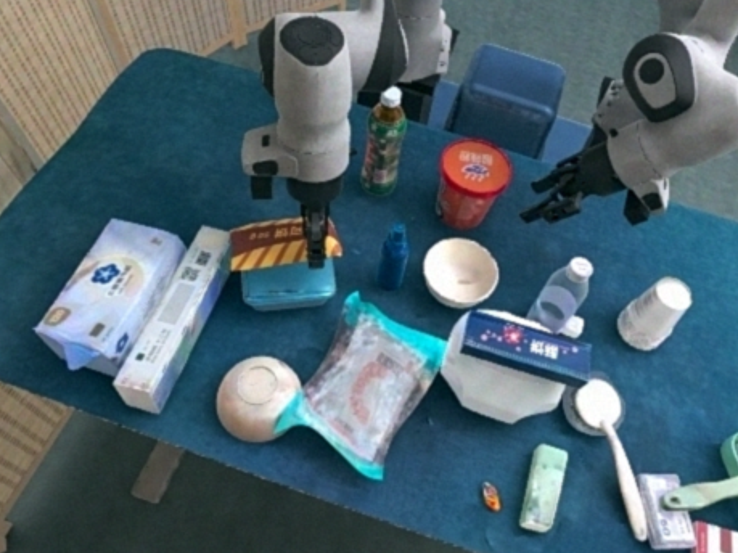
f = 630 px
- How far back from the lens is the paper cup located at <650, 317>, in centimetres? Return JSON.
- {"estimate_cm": 92.1}
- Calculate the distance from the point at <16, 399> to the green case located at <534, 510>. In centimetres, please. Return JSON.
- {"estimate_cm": 107.8}
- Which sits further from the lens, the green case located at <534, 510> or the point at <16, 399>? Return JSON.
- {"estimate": "point at <16, 399>"}
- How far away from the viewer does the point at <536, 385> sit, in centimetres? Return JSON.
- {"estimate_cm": 82.5}
